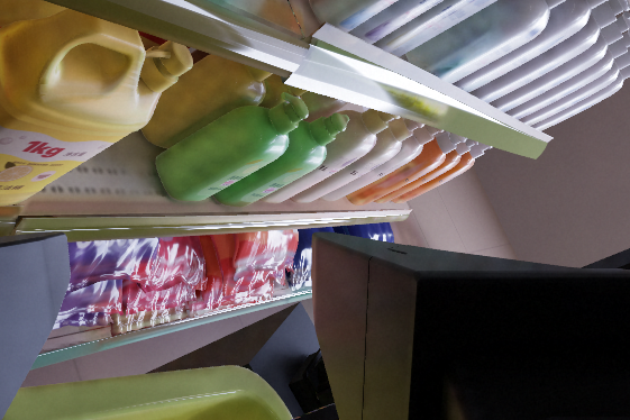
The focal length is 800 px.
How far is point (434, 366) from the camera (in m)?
0.087
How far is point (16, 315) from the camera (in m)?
0.131
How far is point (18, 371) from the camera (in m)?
0.133
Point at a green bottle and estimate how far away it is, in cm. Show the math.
Position in the image: (209, 155)
Edges: (164, 186), (272, 124)
Apparent size = sqrt((272 - 164)**2 + (186 - 124)**2) = 125 px
Actual size ~ 15.0 cm
Depth = focal length * actual size / apparent size = 800 * 15.0 / 125 = 96.0 cm
